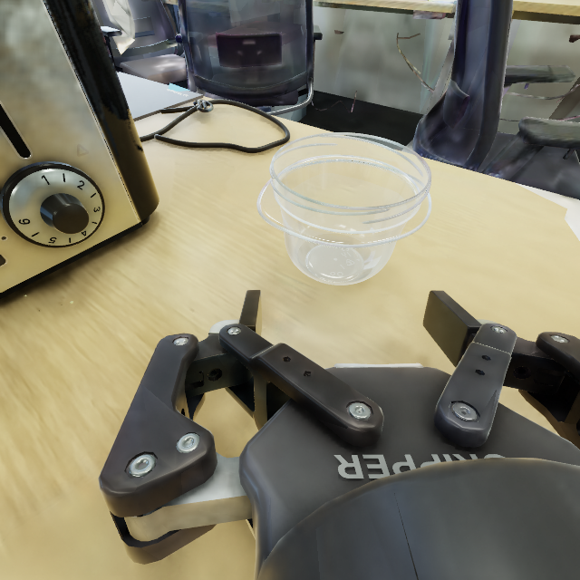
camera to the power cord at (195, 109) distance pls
Roughly 40.4 centimetres from the viewpoint.
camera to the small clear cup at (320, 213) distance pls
Roughly 14.7 centimetres from the viewpoint.
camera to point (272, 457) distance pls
Roughly 7.1 centimetres from the viewpoint.
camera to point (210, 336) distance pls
Roughly 12.1 centimetres from the viewpoint.
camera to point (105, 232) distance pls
Roughly 21.8 centimetres from the viewpoint.
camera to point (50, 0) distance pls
Roughly 14.5 centimetres from the viewpoint.
